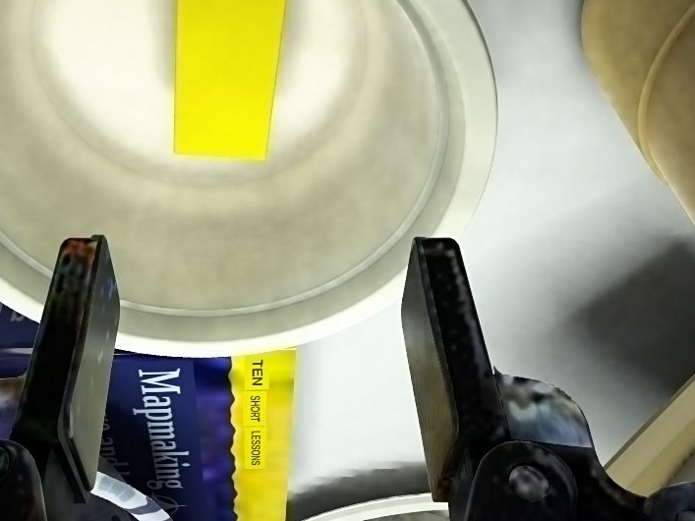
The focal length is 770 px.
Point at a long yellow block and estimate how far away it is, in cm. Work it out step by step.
Location: (226, 53)
Opposite edges: (175, 40), (280, 49)
Size in the image = √((280 - 175)² + (49 - 40)²) = 105 px
Real size ≈ 2.8 cm
Distance from the camera = focal length · real size / size in the image = 770 · 2.8 / 105 = 20.5 cm
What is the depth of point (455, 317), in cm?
11.5
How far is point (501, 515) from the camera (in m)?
0.091
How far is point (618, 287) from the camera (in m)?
0.325
